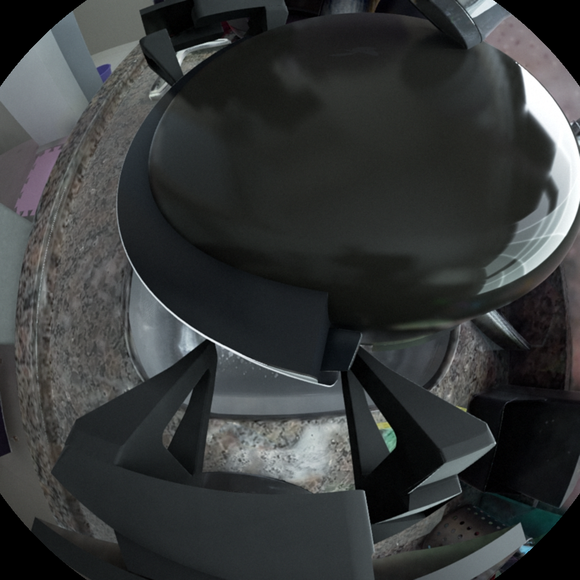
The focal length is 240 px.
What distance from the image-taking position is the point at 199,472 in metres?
0.08

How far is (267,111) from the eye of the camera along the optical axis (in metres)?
0.07

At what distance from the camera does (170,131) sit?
8.1 centimetres

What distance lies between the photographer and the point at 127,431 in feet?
0.14

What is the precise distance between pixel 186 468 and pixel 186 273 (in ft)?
0.26

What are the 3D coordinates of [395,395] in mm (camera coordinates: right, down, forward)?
(29, 30, 60)

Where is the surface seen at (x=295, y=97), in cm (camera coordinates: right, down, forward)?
(0.2, -6.5, 6.4)

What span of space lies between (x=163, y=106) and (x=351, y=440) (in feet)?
0.67

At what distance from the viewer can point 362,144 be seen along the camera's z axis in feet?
0.17

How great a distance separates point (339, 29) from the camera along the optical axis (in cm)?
7.8

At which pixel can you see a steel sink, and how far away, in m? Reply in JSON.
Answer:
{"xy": [122, 316], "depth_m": 0.174}

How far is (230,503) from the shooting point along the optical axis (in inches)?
1.24

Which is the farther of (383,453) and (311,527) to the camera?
(383,453)

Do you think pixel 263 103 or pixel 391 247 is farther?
pixel 263 103

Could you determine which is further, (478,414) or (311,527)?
(478,414)

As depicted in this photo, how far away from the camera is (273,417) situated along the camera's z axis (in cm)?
18.1

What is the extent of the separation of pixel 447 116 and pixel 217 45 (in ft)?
1.35

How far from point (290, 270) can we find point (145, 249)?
51mm

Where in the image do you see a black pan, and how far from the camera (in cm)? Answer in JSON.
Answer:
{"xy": [299, 196], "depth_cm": 5.3}
